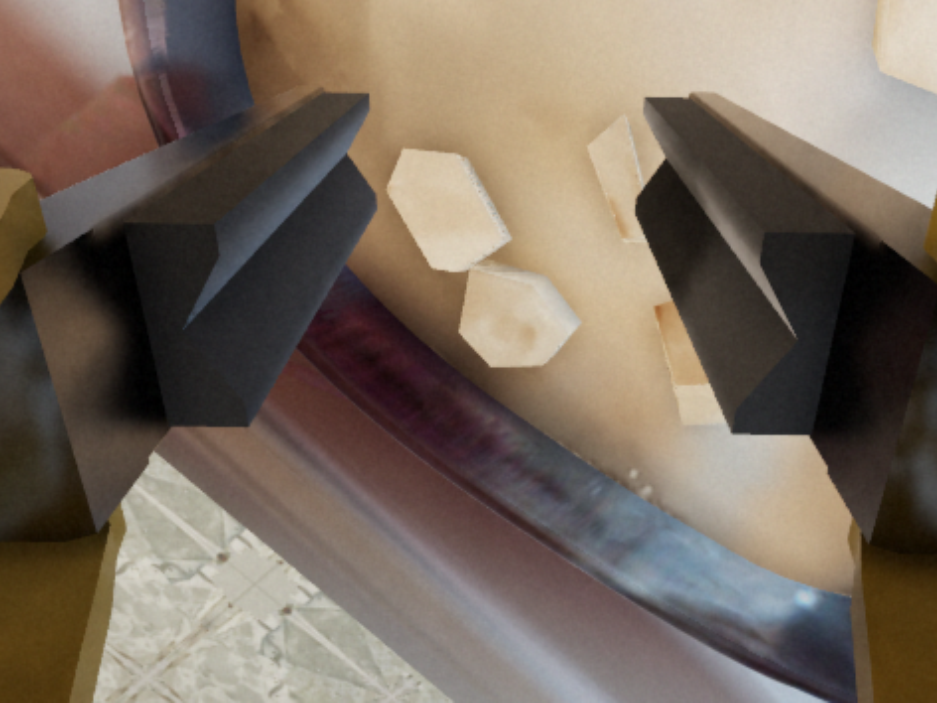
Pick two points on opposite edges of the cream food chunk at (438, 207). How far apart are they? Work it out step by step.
Real span ≈ 2.6 cm
Edge pixels: (407, 226), (481, 182)
Apparent span = √((481 - 407)² + (226 - 182)²) = 86 px
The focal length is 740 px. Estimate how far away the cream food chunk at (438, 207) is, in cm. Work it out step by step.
Distance = focal length · real span / apparent span = 740 · 2.6 / 86 = 22.4 cm
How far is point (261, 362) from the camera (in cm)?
7.3
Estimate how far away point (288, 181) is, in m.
0.080
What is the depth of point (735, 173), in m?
0.078
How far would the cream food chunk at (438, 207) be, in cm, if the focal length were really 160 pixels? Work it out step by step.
Distance = focal length · real span / apparent span = 160 · 2.6 / 86 = 4.8 cm
